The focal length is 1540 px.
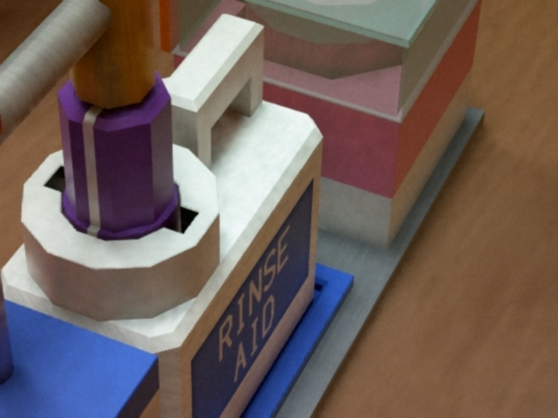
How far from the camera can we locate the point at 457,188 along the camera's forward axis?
0.583 m

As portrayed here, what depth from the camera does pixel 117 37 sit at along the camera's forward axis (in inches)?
14.54

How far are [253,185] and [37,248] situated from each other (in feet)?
0.243

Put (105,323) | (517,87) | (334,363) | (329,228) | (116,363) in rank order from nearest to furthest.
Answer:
(116,363) → (105,323) → (334,363) → (329,228) → (517,87)

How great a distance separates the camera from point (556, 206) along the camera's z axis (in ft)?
1.893

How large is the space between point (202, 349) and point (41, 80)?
11.6 centimetres

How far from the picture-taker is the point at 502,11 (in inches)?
26.24

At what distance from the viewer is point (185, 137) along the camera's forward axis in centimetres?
44.0

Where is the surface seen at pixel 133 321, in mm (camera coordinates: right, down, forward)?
(-39, 30, 412)

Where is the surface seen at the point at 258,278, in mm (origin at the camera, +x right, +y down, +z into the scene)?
(-6, 21, 459)

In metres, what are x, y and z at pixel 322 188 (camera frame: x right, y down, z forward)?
(0.015, -0.007, 0.543)

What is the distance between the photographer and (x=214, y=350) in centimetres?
44.0

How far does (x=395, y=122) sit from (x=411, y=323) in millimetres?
72

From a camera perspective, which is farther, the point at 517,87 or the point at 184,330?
the point at 517,87

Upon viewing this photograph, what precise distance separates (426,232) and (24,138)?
0.525ft

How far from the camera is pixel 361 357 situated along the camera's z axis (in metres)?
0.520

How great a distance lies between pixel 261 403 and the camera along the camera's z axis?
49.0 cm

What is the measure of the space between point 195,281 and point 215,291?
12 mm

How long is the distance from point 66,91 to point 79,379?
0.074 metres

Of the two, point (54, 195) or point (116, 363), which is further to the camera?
point (54, 195)

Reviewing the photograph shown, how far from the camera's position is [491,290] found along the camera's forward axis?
0.544 m

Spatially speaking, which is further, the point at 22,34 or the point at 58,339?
the point at 22,34

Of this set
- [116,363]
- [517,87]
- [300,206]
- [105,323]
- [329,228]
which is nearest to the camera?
[116,363]
